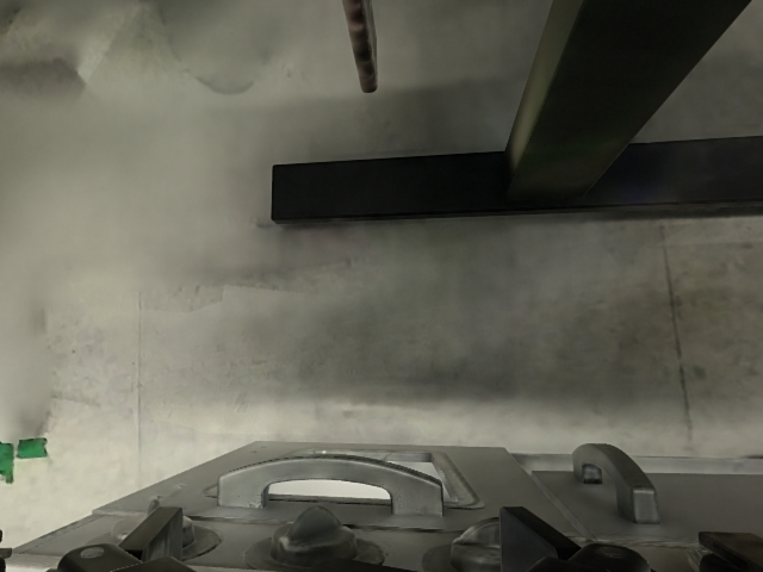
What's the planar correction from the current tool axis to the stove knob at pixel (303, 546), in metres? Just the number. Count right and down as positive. -0.011, 0.026
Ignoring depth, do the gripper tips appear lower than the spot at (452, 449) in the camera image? Yep.
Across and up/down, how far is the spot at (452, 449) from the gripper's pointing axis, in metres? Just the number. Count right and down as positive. 0.122, 0.039
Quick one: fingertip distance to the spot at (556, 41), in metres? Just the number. 0.312
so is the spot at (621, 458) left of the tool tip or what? Nope.
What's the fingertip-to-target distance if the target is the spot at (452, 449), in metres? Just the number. 0.392
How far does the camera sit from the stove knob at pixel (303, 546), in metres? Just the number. 0.224
